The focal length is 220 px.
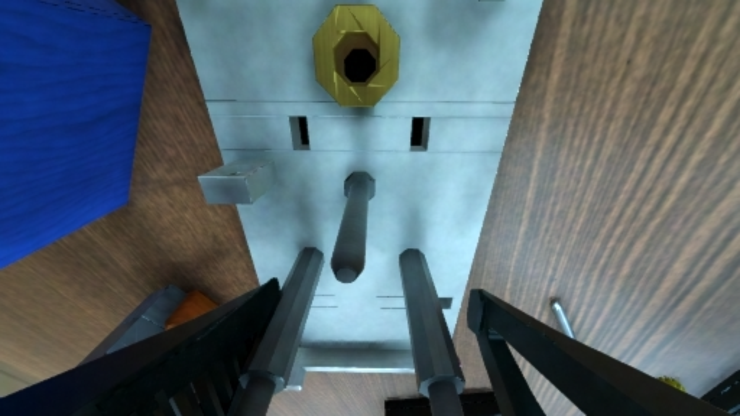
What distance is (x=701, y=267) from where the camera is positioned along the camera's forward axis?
14.6 centimetres

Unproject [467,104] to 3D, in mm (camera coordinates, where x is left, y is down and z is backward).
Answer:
(-36, -38, -82)

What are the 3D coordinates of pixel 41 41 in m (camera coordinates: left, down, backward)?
(0.091, -0.046, -0.061)

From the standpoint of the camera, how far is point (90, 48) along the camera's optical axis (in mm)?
71

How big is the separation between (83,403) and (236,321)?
0.107ft

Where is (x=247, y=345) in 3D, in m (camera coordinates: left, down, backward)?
(0.043, 0.049, -0.077)

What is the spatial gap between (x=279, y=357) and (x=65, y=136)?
0.11 meters

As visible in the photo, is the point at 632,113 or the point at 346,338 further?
the point at 346,338

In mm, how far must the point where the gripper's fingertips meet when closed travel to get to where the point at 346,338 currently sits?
72

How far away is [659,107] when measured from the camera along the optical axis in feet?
0.32

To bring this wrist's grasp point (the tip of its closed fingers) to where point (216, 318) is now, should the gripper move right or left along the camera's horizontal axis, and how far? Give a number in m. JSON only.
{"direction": "left", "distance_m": 0.044}

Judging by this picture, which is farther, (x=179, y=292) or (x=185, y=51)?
(x=179, y=292)

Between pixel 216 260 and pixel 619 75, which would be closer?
pixel 619 75

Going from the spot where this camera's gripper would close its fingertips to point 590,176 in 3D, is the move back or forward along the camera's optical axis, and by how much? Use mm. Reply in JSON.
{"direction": "forward", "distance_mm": 20}

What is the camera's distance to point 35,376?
0.822 ft

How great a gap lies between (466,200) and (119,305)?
27.3cm

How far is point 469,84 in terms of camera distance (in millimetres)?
79

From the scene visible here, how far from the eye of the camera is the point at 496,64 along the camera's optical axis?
0.249 feet

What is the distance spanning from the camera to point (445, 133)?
0.09 meters

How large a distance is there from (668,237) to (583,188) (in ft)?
0.25

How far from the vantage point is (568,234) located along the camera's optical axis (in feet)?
0.44

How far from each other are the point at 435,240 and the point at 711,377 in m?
0.37

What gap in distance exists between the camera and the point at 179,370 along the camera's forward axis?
0.158 feet

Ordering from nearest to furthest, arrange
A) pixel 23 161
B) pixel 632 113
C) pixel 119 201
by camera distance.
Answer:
1. pixel 23 161
2. pixel 632 113
3. pixel 119 201

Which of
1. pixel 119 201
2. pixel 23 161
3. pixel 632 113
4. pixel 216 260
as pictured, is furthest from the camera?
pixel 216 260

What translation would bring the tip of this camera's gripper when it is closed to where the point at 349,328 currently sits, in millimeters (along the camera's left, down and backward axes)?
(15, 39, -46)

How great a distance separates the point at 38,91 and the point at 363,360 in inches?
7.13
